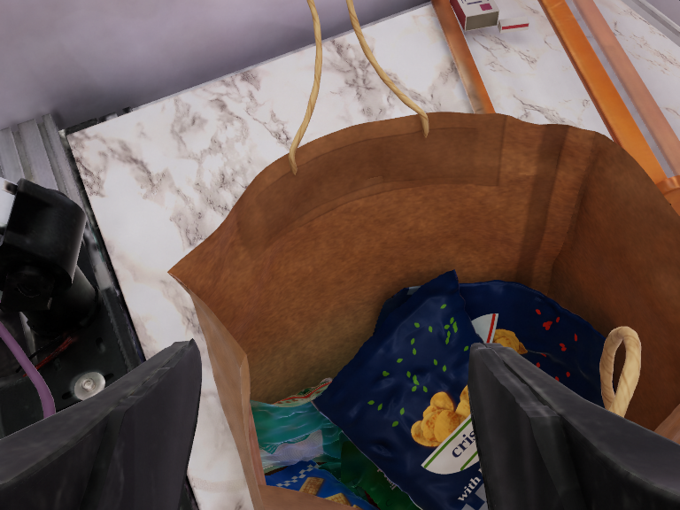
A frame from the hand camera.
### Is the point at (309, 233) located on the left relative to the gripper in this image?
yes

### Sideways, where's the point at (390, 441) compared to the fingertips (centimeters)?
3.1cm right

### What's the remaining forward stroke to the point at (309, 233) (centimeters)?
19.0cm

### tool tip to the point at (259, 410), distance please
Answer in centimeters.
30.4cm

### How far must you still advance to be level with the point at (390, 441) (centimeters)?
12.5cm

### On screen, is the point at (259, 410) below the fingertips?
yes

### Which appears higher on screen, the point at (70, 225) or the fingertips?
the point at (70, 225)

